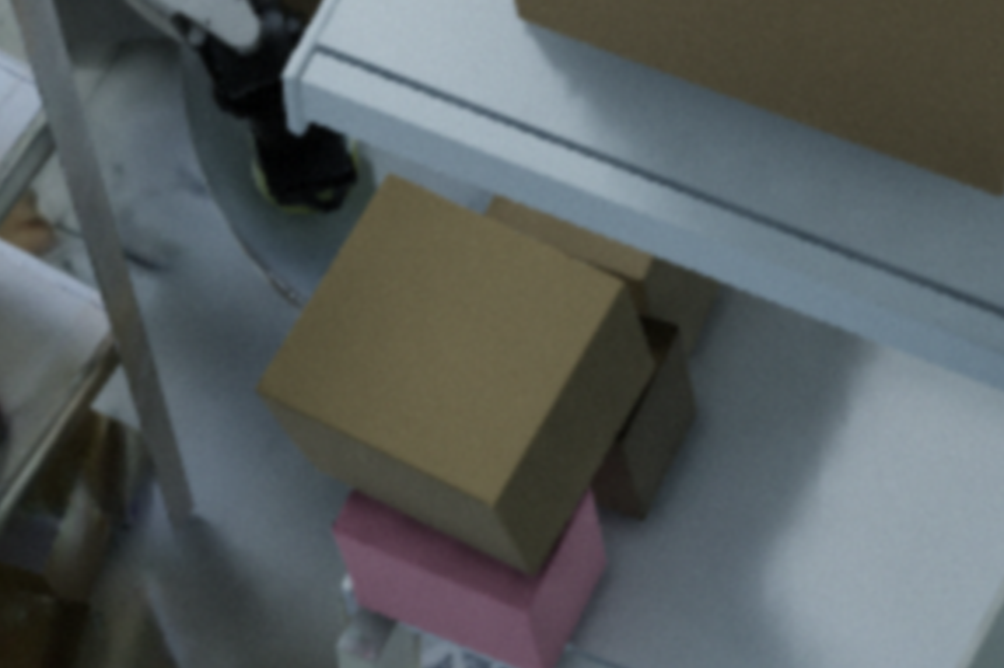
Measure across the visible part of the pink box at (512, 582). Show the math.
True size: about 14.9 cm
Edges: (354, 585), (598, 581)
Size in pixels = sqrt((598 - 354)^2 + (585 - 581)^2) = 244 px
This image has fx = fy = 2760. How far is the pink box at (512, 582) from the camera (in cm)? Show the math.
Distance = focal length * true size / size in pixels = 2760 * 14.9 / 244 = 168.5 cm
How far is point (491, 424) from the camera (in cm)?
148.3
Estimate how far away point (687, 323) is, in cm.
173.1
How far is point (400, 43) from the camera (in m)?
1.173
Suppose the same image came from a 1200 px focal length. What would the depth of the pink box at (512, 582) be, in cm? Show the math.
Distance = focal length * true size / size in pixels = 1200 * 14.9 / 244 = 73.3 cm
